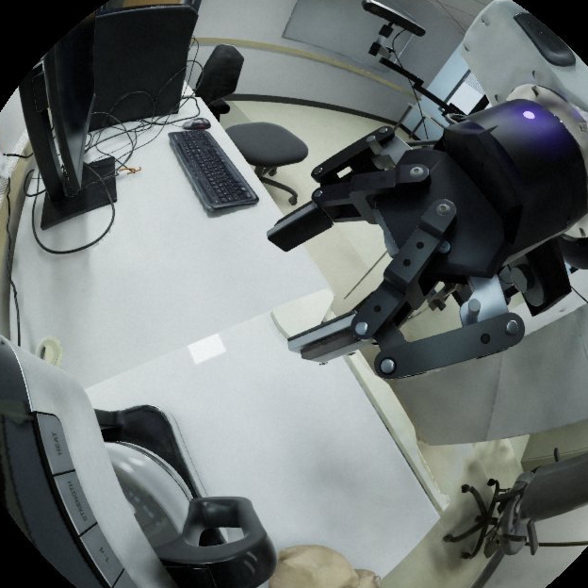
1. I want to know how far pixel (555, 453) is from the camera.
I'd estimate 25.6 inches.
2. how far away is the black chair near (260, 148) from the camera in this shot
Estimated at 48.4 inches.
3. The crumpled tan bag near (315, 580) is how far from the camera?
It's about 6.0 inches away.
4. What depth does the camera see the black keyboard near (195, 145) at?
That's 27.3 inches.
5. Please report the distance between the lens and the office chair near (524, 489).
Maybe 24.5 inches.
6. Tell me how far into the scene the computer monitor near (89, 199) sits, measured from the camera.
The computer monitor near (89, 199) sits about 19.5 inches away.
7. Is pixel (383, 343) or pixel (528, 379) the nearer one?
Pretty sure it's pixel (383, 343).
